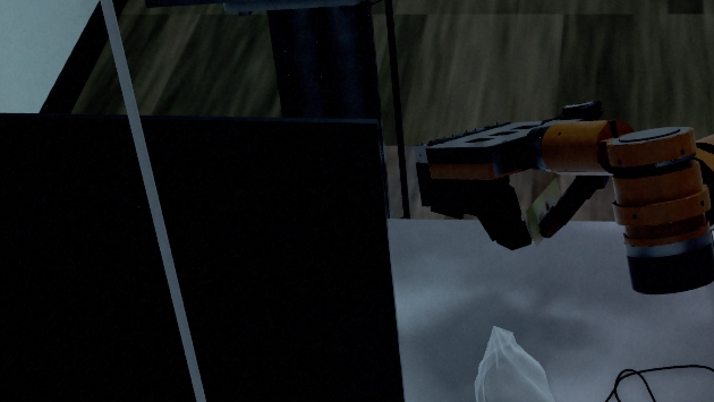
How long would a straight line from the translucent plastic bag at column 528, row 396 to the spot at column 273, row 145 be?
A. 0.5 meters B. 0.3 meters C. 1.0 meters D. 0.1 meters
A
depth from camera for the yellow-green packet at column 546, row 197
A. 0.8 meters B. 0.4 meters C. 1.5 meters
C
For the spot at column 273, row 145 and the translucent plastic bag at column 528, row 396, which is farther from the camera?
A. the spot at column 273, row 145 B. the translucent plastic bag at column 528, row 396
B
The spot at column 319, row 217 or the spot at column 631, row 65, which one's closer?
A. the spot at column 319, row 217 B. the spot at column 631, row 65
A
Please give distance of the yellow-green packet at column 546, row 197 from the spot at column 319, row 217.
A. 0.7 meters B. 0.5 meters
B
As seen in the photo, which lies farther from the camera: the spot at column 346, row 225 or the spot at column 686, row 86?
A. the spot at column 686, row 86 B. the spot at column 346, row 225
A
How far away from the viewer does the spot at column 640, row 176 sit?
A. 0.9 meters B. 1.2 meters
B
